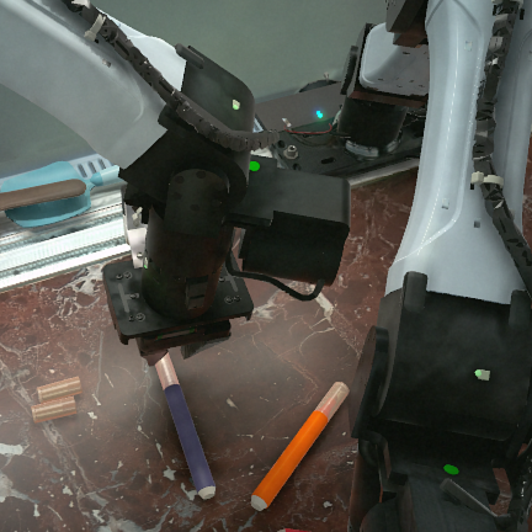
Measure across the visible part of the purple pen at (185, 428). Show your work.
Physical size ≈ 9.8 cm
Edges: (171, 384), (209, 497)
Apparent size = √((209 - 171)² + (497 - 384)²) = 119 px
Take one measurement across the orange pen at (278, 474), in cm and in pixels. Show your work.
Physical size ≈ 9.8 cm
Edges: (254, 508), (323, 414)
Apparent size = √((323 - 254)² + (508 - 414)²) = 117 px
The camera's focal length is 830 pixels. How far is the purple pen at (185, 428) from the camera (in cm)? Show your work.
Distance from the camera = focal length · physical size / apparent size = 830 · 9.8 / 119 = 68.4 cm
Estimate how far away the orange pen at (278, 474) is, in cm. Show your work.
Distance from the camera = focal length · physical size / apparent size = 830 · 9.8 / 117 = 69.5 cm
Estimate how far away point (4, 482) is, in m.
0.66
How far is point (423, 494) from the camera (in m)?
0.39
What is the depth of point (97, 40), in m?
0.44
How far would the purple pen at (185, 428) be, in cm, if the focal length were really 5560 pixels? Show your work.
Distance from the camera = focal length · physical size / apparent size = 5560 · 9.8 / 119 = 457.9 cm
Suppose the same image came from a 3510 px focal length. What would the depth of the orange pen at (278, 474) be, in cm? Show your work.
Distance from the camera = focal length · physical size / apparent size = 3510 · 9.8 / 117 = 294.0 cm
